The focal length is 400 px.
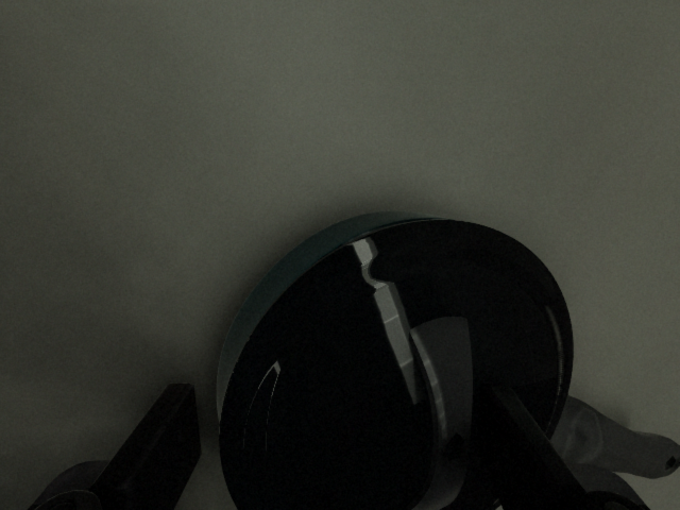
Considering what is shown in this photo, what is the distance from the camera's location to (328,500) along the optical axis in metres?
0.107

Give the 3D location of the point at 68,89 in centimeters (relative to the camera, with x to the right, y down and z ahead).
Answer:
(-6.6, -4.0, 9.7)

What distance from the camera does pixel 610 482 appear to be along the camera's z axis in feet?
0.270

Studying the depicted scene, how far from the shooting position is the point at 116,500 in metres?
0.077

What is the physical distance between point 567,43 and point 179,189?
13.7 centimetres

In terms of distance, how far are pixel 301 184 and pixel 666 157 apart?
15.3 cm

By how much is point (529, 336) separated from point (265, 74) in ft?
0.346

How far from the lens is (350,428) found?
0.336 feet

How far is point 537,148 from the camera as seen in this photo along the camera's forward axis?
14.2 centimetres

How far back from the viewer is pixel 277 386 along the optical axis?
3.75 inches

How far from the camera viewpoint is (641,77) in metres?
0.149

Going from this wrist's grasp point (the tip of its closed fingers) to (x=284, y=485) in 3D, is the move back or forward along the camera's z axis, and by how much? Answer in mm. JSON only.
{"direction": "back", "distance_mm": 25}

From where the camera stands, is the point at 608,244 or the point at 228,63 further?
the point at 608,244

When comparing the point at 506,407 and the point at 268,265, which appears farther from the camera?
the point at 268,265

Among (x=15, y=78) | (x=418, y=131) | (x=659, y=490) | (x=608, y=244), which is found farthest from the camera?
(x=659, y=490)

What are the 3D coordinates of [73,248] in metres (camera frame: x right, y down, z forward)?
(-0.071, -0.002, 0.105)

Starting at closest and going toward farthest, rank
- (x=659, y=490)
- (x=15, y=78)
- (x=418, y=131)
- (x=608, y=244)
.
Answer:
(x=15, y=78), (x=418, y=131), (x=608, y=244), (x=659, y=490)

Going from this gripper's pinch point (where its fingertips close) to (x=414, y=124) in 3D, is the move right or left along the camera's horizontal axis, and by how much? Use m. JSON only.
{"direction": "right", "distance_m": 0.024}

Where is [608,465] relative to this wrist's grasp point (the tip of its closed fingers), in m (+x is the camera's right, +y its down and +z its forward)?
(0.108, 0.040, 0.031)

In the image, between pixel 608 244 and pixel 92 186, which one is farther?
pixel 608 244

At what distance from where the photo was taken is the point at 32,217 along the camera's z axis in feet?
0.331

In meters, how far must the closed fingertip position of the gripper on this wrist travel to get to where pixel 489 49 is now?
0.120

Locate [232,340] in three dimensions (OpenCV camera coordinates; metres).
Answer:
(-0.031, 0.025, 0.114)

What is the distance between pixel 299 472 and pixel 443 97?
0.118 metres

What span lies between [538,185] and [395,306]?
85 mm

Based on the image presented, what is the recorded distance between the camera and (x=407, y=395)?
105mm

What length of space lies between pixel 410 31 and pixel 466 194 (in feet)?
0.181
